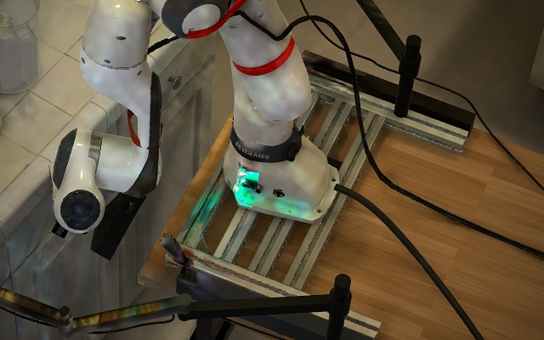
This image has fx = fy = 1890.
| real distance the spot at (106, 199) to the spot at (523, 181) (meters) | 0.84 |
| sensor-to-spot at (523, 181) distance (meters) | 3.67 |
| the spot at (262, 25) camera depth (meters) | 3.17 |
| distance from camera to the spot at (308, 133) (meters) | 3.71 |
